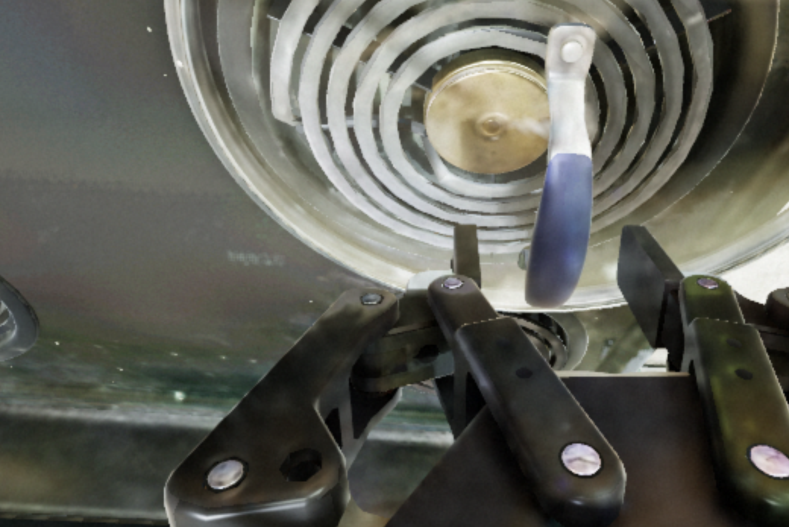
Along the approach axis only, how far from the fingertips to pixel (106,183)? 11.5 centimeters
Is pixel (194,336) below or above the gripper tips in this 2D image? below
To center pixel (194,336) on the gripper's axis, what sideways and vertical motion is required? left: 24.1 centimeters and down: 16.7 centimeters
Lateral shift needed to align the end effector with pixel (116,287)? left: 26.9 centimeters
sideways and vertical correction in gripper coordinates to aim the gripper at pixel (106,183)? left: 22.3 centimeters and down: 1.5 centimeters
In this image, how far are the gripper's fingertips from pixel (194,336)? 35.0 centimeters
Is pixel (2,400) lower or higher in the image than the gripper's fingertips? lower
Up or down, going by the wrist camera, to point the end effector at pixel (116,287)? down
